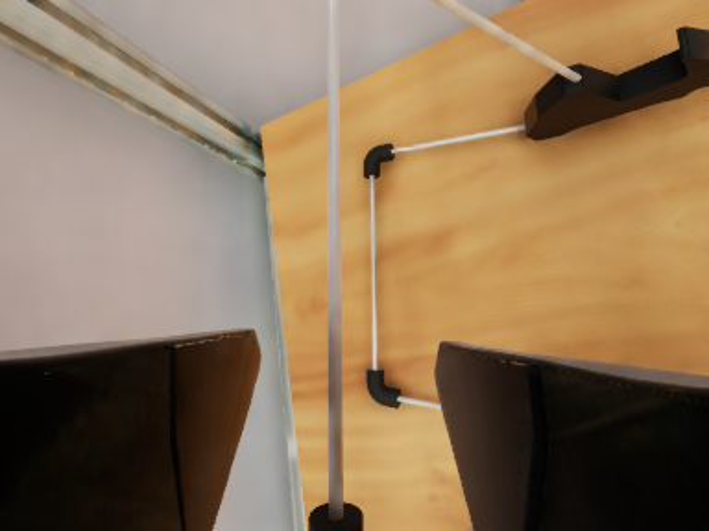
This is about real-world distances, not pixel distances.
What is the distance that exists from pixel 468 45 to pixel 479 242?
0.419ft

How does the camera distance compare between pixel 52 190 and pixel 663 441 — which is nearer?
pixel 663 441

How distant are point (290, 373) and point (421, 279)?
11.3cm

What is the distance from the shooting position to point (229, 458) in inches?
2.78

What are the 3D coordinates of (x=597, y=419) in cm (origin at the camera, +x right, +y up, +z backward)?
(2.5, -1.6, -3.5)

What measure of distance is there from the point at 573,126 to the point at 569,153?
14 mm

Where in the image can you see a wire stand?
(549, 106)

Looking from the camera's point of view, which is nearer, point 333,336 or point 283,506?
point 333,336

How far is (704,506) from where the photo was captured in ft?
0.080

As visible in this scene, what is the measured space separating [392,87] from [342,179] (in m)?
0.071

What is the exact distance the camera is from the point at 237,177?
1.015 feet

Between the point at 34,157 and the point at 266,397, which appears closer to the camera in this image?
the point at 34,157

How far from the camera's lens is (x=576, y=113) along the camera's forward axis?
0.542ft

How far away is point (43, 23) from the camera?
0.165 meters

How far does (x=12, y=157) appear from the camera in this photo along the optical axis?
16.3cm

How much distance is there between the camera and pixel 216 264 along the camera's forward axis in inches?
10.43

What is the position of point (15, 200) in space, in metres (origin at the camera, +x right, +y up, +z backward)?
(-0.160, 0.031, -0.161)

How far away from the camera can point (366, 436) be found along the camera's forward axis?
21.0 cm
